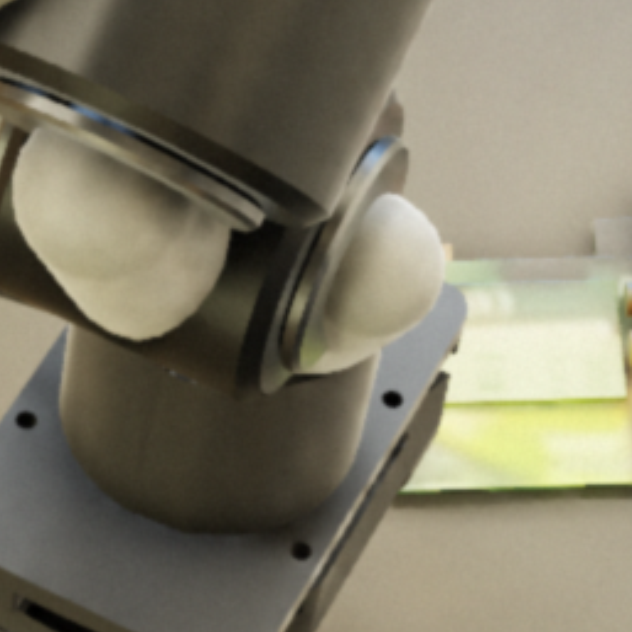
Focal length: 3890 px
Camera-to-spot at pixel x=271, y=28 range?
about 55.4 cm
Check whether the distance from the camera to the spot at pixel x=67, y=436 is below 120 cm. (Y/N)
Y
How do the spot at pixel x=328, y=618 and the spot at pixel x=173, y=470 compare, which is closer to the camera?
the spot at pixel x=173, y=470
